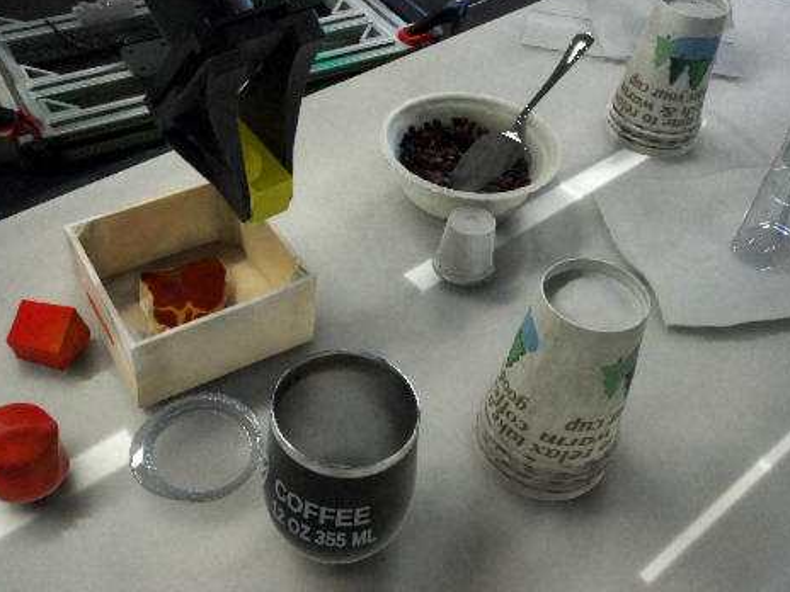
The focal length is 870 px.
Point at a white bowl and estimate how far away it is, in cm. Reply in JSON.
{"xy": [395, 128], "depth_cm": 75.7}
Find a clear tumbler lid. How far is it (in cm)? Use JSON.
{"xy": [200, 438], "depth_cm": 56.7}
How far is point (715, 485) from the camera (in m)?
0.57
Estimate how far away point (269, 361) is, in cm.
62.6
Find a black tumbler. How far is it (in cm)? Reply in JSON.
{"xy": [361, 477], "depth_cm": 43.5}
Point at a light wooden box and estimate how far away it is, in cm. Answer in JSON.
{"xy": [273, 273], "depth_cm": 65.8}
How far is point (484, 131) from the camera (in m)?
0.79
